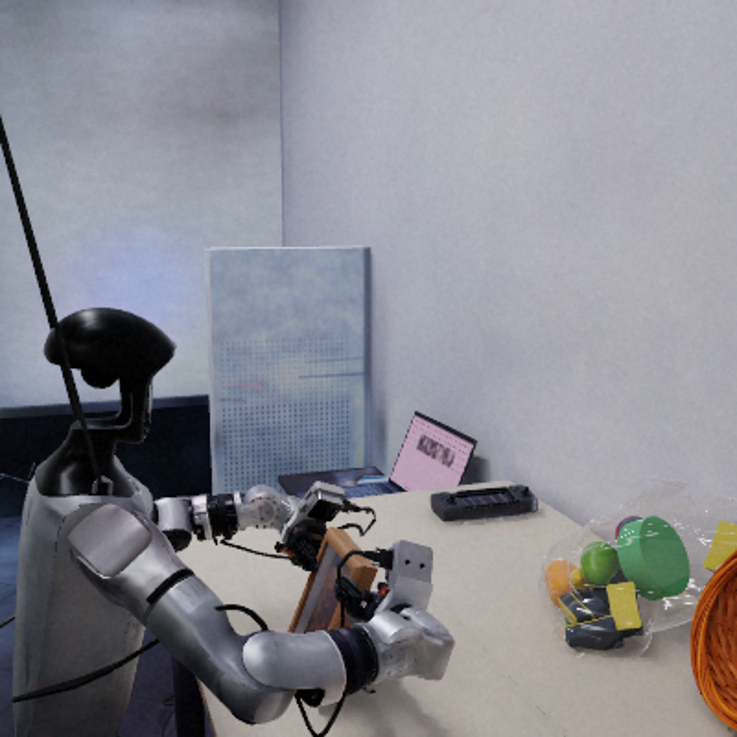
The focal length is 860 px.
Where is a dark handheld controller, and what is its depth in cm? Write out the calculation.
Location: (450, 502)
Endpoints: (431, 508), (537, 497)
Size in pixels = √((537 − 431)² + (508 − 497)²) = 107 px
Real size ≈ 22.6 cm
Depth = focal length × real size ÷ size in pixels = 860 × 22.6 ÷ 107 = 181.6 cm
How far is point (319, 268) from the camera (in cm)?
286.1
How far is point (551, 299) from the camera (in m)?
1.821
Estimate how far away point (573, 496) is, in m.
1.781
